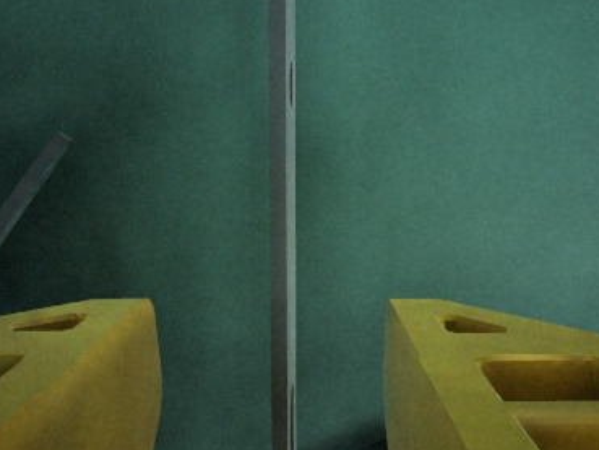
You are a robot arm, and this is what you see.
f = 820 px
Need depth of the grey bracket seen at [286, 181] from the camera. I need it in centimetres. 8.4 centimetres
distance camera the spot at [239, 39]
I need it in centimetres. 11.0 centimetres
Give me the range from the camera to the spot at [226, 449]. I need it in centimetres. 13.1 centimetres
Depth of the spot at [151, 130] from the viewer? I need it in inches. 4.5 inches
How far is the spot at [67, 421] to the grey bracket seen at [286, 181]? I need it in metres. 0.034 metres
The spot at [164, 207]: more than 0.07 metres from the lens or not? Yes
